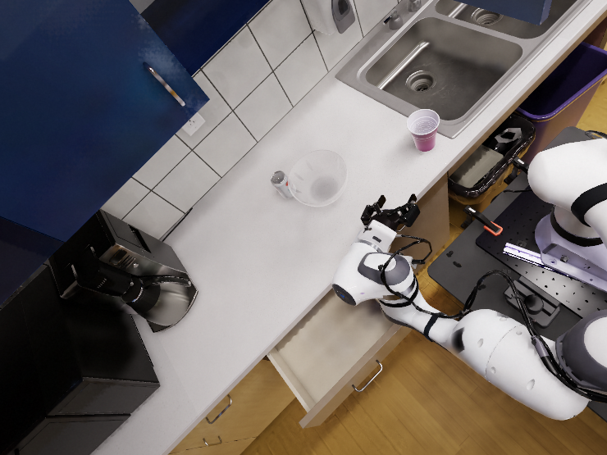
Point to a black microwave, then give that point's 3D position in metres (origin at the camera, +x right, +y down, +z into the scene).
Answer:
[57,347], at (-0.660, 0.317, 0.959)

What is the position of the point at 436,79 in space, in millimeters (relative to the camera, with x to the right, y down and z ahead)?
(510, -579, 1426)

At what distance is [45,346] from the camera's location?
97.3 cm

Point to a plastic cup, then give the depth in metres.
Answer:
(424,140), 1.111 metres

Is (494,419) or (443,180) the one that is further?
(494,419)

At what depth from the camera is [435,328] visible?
0.802 metres

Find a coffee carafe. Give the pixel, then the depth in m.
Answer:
(152, 298), 1.119 m

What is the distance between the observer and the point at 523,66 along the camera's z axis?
3.843ft

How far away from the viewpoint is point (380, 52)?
1406 millimetres

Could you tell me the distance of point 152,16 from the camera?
843mm

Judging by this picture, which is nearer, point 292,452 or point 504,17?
point 504,17

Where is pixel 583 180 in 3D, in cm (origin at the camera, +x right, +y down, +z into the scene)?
(45.6, -8.0, 63.6)

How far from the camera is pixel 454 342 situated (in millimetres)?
679

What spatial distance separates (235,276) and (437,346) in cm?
105.0

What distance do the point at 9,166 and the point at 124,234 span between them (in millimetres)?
510

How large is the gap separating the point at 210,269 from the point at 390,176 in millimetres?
685

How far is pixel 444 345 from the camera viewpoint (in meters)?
0.763

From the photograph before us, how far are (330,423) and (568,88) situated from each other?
188.8 centimetres

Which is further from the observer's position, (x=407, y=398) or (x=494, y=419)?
(x=407, y=398)

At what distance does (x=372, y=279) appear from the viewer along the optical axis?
32.12 inches
